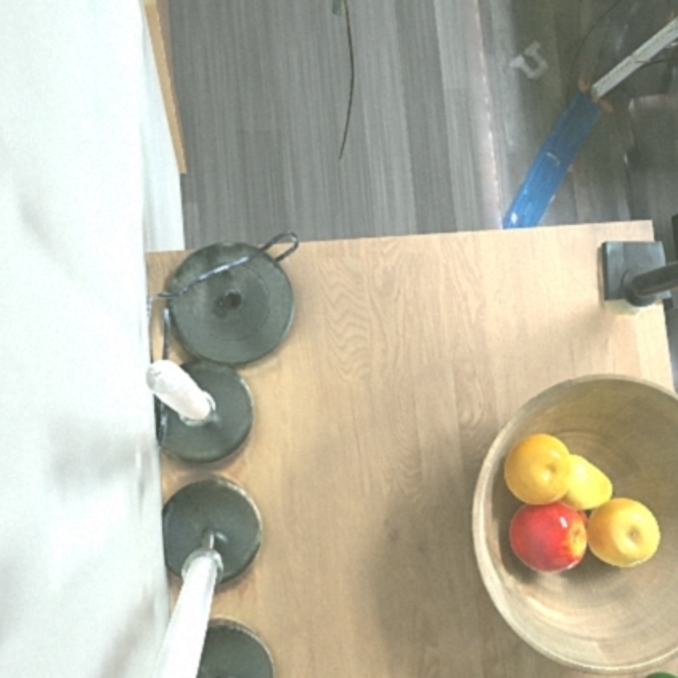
What's the distance to the golden-yellow fruit located at [529, 473] from the camera position (inches)?
27.3in.
camera to the white candle located at [163, 371] longer than camera to the spot at [240, 346]?
Nope.
Depth to the dark round stand located at [208, 513], please. Use inches.
28.3in.
how far the white candle located at [163, 371] from the golden-yellow fruit located at [529, 473]
Use inches.
20.6in.
Which one is farther, camera-wise: the spot at [183, 657] or the spot at [617, 388]?
The spot at [617, 388].
Say how far the spot at [624, 449] is from the spot at [545, 575]. Use inches.
7.0in.
what is distance of the spot at [545, 575] to the camera
Use inches.
29.4in.
